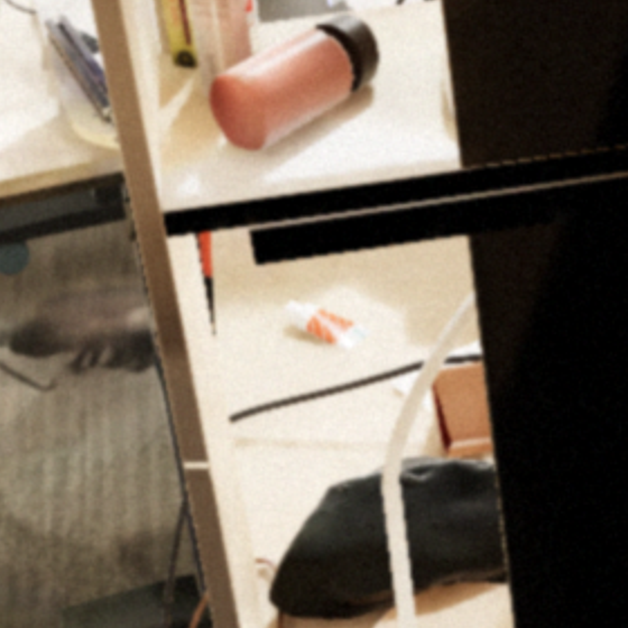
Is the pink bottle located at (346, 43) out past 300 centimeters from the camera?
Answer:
nope
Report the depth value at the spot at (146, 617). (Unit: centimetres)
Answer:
roughly 328 centimeters
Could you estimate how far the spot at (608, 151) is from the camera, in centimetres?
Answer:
roughly 172 centimeters
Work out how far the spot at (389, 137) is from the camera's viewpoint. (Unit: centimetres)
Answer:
roughly 177 centimeters
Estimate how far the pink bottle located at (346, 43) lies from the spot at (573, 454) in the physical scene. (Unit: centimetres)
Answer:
roughly 31 centimeters
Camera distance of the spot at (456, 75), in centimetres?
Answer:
roughly 169 centimeters
